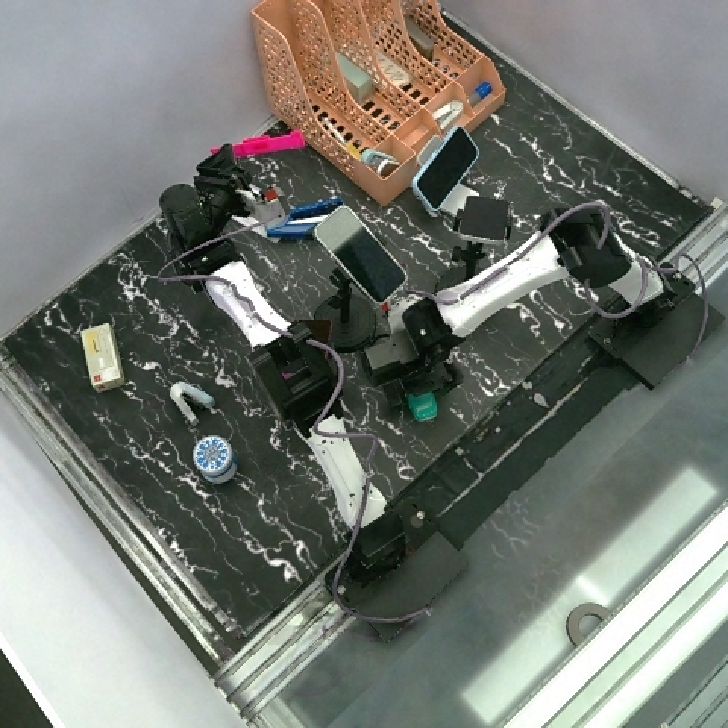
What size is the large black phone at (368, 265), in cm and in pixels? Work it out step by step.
Actual size ≈ 15.2 cm
Edge pixels: (326, 216), (394, 294)
Size in the image = √((394 − 326)² + (294 − 216)²) = 103 px
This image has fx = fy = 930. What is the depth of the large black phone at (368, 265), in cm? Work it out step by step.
Distance = focal length × actual size / size in the image = 930 × 15.2 / 103 = 137.2 cm
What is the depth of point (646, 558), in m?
1.453
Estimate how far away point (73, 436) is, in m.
1.653
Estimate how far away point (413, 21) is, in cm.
184.2
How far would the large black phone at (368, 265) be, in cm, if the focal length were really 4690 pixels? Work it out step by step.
Distance = focal length × actual size / size in the image = 4690 × 15.2 / 103 = 692.1 cm
